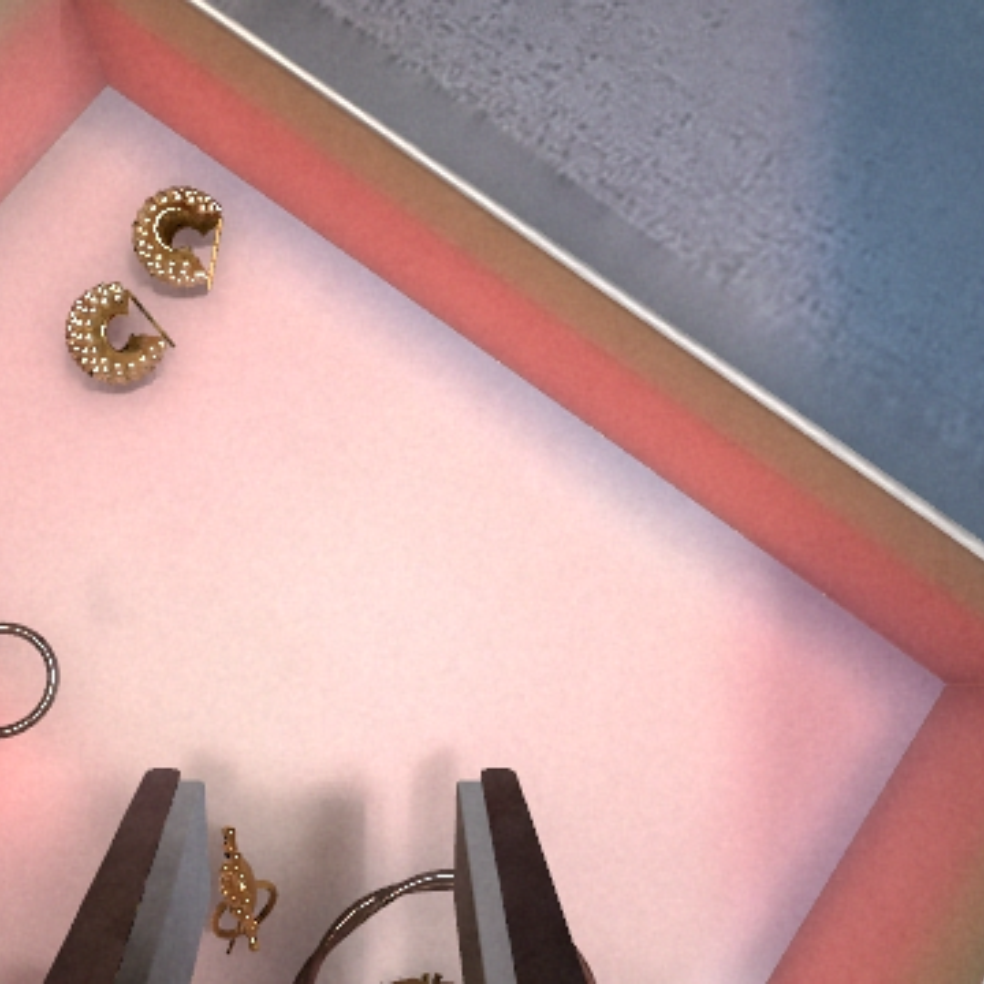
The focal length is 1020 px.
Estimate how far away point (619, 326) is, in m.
0.15
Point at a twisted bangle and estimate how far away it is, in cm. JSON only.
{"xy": [326, 947], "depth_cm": 17.2}
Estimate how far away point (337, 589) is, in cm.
18.6
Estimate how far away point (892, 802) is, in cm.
18.0
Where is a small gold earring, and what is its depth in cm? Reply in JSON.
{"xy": [184, 266], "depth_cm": 18.4}
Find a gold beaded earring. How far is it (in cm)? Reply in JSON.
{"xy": [83, 326], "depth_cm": 17.8}
